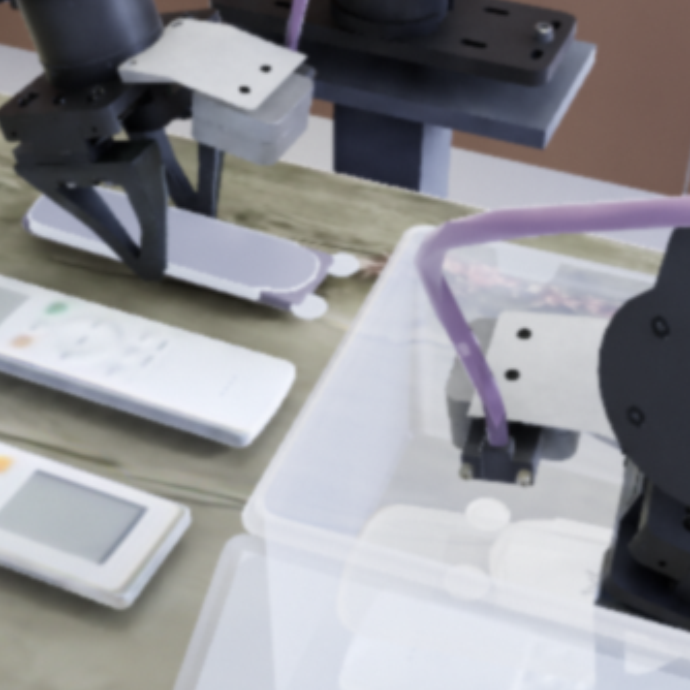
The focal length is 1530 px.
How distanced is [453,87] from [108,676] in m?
0.424

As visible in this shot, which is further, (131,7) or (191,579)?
(131,7)

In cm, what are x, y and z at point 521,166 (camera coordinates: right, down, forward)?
(25.0, -25.3, 216.7)

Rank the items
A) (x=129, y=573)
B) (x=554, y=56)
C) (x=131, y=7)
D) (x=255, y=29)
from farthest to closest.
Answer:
(x=255, y=29) > (x=554, y=56) > (x=131, y=7) > (x=129, y=573)

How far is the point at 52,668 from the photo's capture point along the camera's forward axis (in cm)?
56.0

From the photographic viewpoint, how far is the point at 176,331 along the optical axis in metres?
0.682

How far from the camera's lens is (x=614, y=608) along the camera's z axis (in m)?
0.454

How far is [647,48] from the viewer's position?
1.992m

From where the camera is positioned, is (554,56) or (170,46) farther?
(554,56)

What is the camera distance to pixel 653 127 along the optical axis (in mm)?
2057

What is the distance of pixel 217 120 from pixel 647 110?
58.53 inches

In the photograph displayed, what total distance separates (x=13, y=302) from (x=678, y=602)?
36.2cm

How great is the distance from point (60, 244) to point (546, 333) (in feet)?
1.118

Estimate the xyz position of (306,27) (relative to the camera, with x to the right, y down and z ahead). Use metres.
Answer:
(-0.021, -0.175, 0.847)

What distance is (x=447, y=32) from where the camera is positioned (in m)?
0.840

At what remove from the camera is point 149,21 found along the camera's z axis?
0.675 m

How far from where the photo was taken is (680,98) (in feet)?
6.615

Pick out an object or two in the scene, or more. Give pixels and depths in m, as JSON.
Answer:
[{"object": "grey-purple elongated slab", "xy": [263, 271], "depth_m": 0.721}]
